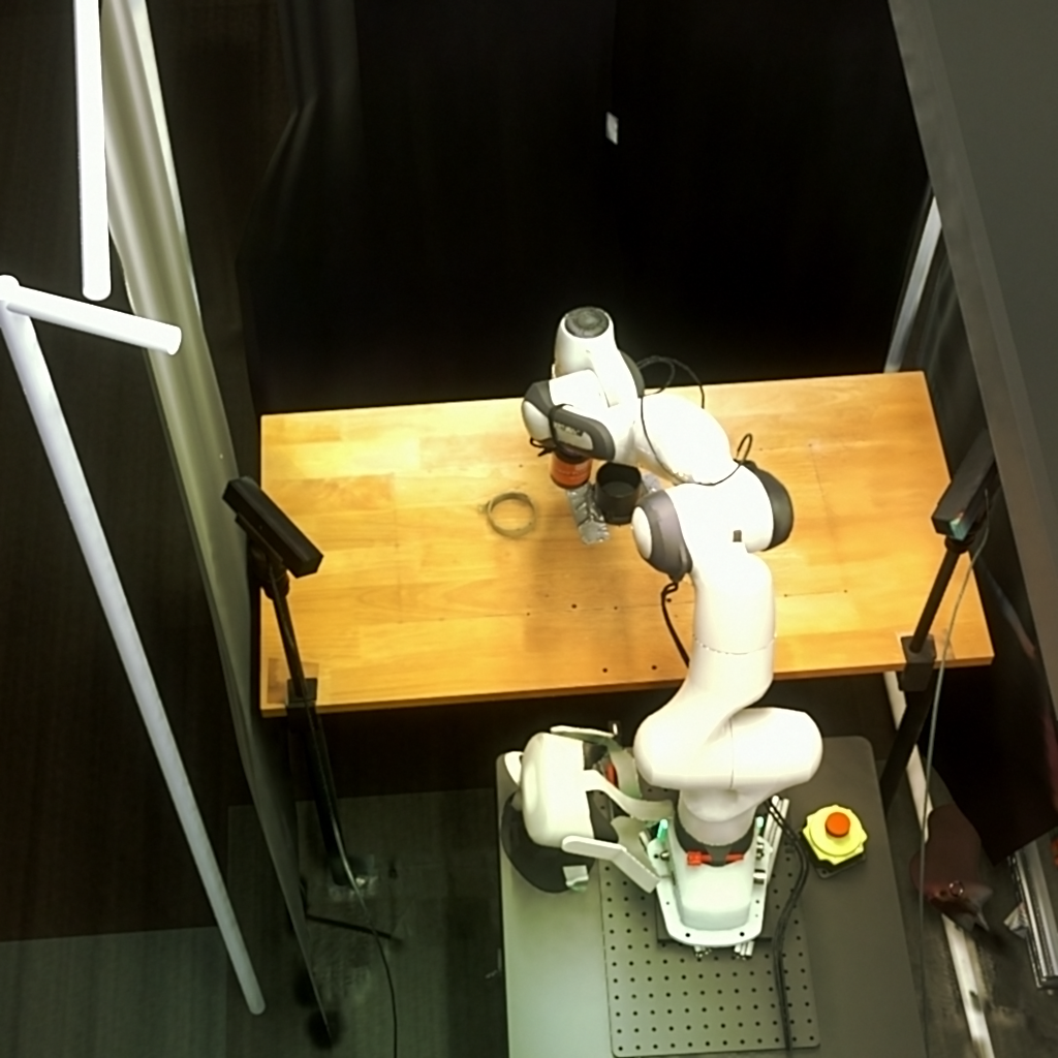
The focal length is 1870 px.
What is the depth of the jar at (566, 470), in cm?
307.2
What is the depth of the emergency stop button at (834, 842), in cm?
298.0
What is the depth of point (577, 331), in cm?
276.4
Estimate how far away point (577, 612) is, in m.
3.12
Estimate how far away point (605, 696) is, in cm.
400.8
